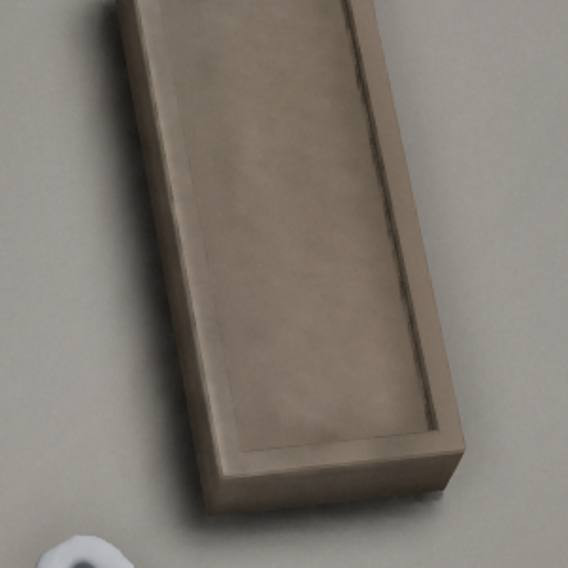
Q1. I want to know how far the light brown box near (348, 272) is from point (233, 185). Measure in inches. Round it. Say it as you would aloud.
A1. one inch

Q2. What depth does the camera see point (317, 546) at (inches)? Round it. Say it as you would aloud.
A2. twenty-six inches

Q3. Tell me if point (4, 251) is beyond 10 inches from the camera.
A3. yes

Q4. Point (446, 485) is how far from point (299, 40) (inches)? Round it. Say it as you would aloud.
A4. four inches

